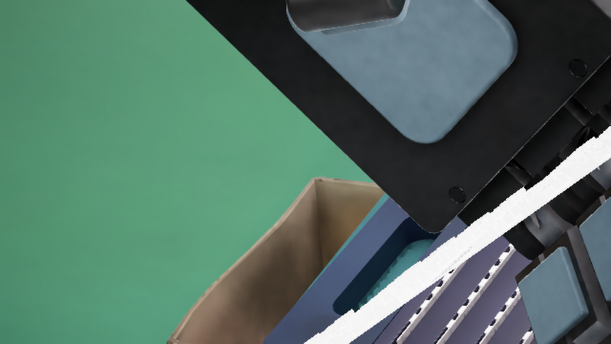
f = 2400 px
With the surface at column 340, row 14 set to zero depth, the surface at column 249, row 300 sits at 4 feet.
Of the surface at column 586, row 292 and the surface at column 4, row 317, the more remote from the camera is the surface at column 4, row 317.
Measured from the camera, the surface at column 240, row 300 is 6 feet away.
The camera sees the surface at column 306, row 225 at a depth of 6 feet.
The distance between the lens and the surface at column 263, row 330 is 6 feet.
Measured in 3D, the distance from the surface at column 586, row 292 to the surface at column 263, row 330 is 4 feet.
